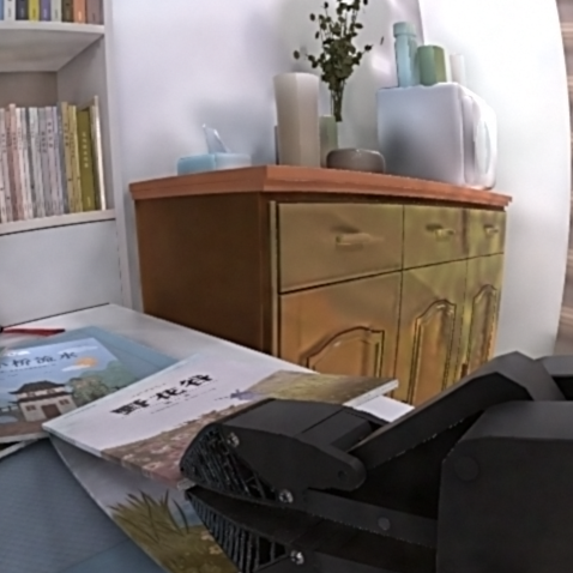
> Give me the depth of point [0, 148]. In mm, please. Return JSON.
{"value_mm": 712}
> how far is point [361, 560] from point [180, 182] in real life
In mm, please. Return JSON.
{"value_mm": 726}
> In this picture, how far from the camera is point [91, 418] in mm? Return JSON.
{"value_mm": 303}
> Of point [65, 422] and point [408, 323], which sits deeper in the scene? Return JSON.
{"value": "point [408, 323]"}
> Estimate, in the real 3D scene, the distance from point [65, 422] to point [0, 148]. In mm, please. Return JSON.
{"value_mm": 650}
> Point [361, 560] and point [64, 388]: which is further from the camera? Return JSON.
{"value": "point [64, 388]"}
